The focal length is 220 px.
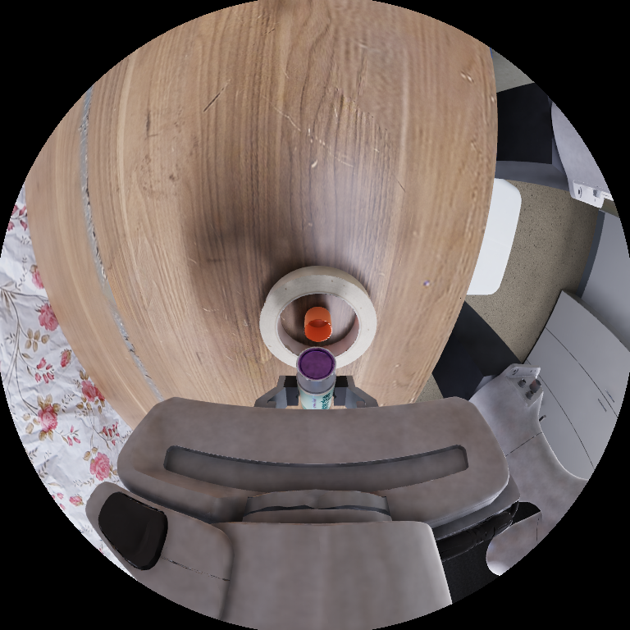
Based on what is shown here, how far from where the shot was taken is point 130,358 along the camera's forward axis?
27.6cm

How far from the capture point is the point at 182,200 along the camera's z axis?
0.530 ft

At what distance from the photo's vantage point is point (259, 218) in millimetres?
176

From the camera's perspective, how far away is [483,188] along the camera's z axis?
0.492 ft

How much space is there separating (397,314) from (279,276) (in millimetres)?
132

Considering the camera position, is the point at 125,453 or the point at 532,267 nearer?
the point at 125,453

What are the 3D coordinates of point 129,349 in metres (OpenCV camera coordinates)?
(-0.299, 0.055, 0.264)

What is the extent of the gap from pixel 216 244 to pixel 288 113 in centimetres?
13.5

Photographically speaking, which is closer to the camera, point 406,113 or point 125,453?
point 125,453

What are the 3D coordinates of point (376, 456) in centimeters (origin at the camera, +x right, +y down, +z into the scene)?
(2.7, 6.3, 8.1)

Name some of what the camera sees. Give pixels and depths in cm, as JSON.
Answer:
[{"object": "tape roll", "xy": [364, 307], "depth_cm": 19.8}, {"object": "orange cap", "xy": [315, 321], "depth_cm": 23.2}, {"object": "glue stick", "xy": [310, 382], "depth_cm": 12.5}]

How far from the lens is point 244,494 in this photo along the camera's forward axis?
6.2cm

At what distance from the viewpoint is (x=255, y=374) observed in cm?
28.0

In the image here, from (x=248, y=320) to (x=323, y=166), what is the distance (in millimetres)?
171

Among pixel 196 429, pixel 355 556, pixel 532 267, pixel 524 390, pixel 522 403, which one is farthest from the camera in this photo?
pixel 532 267

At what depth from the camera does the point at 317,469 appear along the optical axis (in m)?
0.079

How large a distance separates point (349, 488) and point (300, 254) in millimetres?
180

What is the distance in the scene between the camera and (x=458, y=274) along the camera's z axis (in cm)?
20.3
